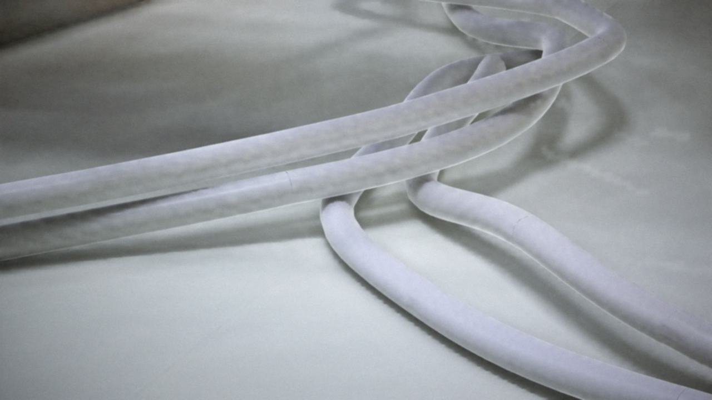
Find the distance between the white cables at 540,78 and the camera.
18.9 in
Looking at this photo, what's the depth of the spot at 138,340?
15.6 in
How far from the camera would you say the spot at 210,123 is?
20.9 in
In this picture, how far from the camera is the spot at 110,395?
14.7 in
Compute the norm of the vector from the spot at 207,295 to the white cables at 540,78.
4.2 in
